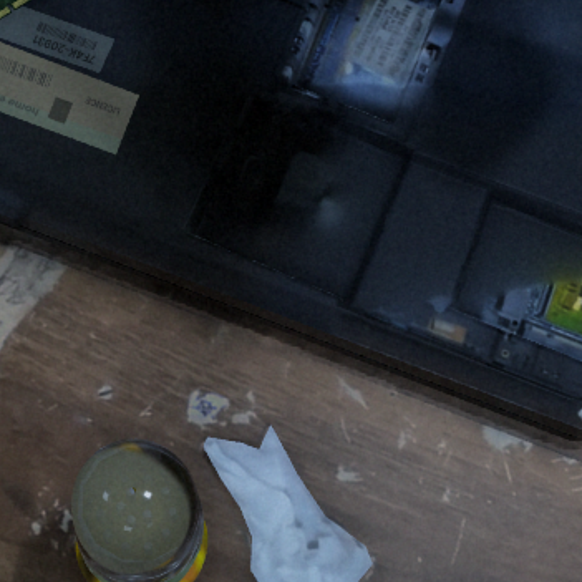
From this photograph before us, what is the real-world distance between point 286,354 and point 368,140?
0.316 ft

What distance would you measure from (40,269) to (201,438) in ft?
0.33

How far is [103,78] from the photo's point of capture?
629mm

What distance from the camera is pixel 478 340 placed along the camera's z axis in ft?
2.02

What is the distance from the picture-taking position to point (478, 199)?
63.2cm

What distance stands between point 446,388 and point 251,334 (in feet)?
0.28

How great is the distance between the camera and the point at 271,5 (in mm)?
645

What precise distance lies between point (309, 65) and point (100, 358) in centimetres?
15.3

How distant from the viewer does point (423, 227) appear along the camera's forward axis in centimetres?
62.6

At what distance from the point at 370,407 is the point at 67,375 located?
0.13 m

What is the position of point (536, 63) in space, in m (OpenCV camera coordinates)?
(0.104, -0.096, 0.649)

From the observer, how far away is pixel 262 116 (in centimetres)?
63.9

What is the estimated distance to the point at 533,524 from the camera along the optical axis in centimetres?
62.3

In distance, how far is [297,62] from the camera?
64.6 cm

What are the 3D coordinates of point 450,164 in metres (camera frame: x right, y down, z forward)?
(0.066, -0.052, 0.632)

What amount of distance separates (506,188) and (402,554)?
6.21 inches

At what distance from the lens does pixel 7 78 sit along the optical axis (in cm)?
62.4

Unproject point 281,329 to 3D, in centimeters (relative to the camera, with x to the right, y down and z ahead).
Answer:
(-0.4, 1.6, 63.3)
